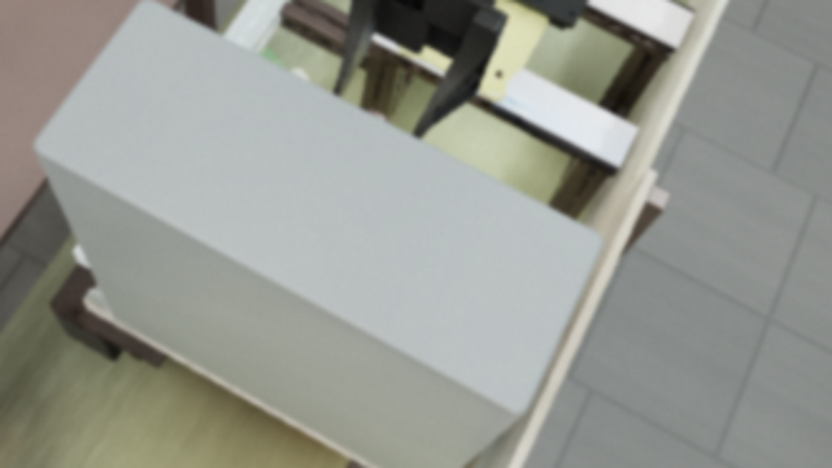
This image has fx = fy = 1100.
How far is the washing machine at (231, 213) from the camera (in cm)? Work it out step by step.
Real size ≈ 37.5 cm
Edge pixels: (51, 117), (540, 378)
Size in the image = √((540 - 51)² + (378 - 117)²) = 554 px
Depth = focal length × real size / size in the image = 1100 × 37.5 / 554 = 74.5 cm
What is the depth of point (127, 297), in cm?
101.9
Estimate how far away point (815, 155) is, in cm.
234.6
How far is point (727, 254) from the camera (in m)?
2.232
